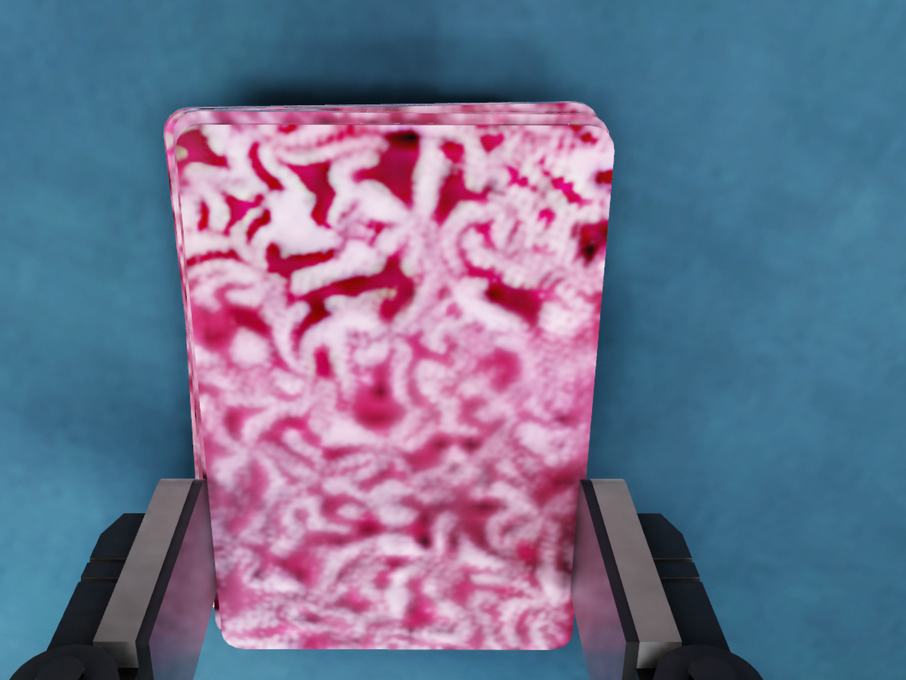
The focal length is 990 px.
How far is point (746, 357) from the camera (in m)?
0.168
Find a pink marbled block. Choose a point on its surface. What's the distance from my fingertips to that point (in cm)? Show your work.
Where the fingertips would meet: pixel (393, 539), depth ~ 15.3 cm
Pink marbled block: pixel (423, 463), depth ~ 14.8 cm
Forward = object depth - fingertip depth = 14.8 - 15.3 = -0.5 cm
Right of the fingertips ~ 0.5 cm
Down from the fingertips ~ -1.2 cm
Total distance = sqrt(forward**2 + right**2 + down**2) = sqrt((-0.5)**2 + 0.5**2 + (-1.2)**2) = 1.4 cm
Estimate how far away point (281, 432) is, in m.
0.146
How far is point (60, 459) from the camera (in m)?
0.176
